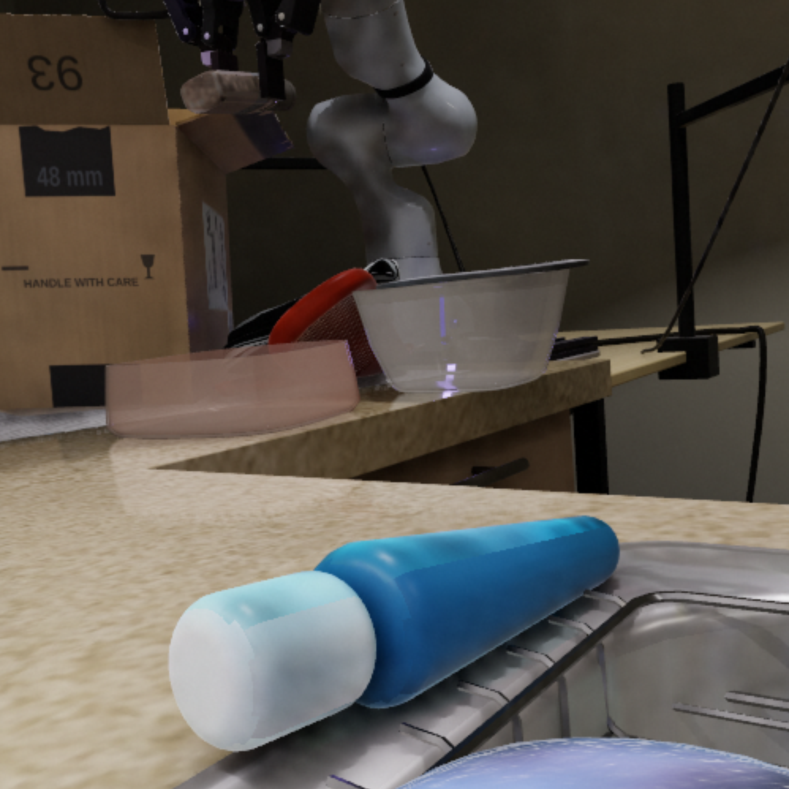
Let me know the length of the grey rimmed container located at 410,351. roughly 162 millimetres
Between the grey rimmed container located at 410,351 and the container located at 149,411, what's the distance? roughly 223 millimetres
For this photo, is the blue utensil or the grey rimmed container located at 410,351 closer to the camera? the blue utensil
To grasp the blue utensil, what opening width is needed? roughly 30 millimetres
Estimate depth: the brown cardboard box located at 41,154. roughly 748 millimetres
